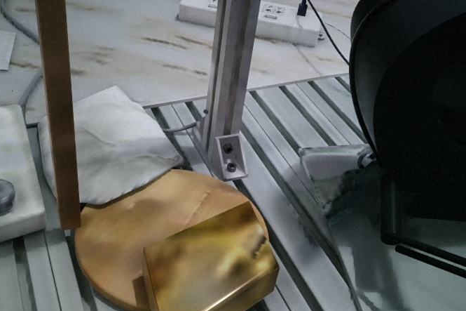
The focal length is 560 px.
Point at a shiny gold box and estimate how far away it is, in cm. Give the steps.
Location: (203, 255)
Edges: (149, 303), (271, 249)
Span in pixels = √((271 − 149)² + (303 − 249)²) = 133 px
Actual span ≈ 10.6 cm
Depth = focal length × actual span ÷ span in pixels = 560 × 10.6 ÷ 133 = 44.6 cm
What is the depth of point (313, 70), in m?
0.78
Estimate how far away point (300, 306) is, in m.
0.47
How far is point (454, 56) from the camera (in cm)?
44.0
